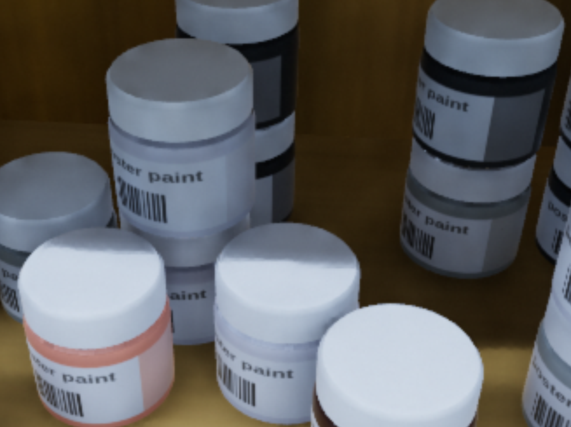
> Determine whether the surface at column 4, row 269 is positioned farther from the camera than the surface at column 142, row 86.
yes
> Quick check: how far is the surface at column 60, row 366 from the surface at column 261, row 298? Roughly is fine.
7cm
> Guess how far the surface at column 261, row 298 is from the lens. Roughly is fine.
28cm
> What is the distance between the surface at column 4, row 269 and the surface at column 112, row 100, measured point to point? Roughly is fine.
9cm
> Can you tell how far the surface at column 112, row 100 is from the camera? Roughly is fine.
28cm
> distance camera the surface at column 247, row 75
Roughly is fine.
28cm
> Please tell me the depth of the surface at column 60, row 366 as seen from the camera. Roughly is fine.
28cm
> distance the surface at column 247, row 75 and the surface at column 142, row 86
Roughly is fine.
3cm
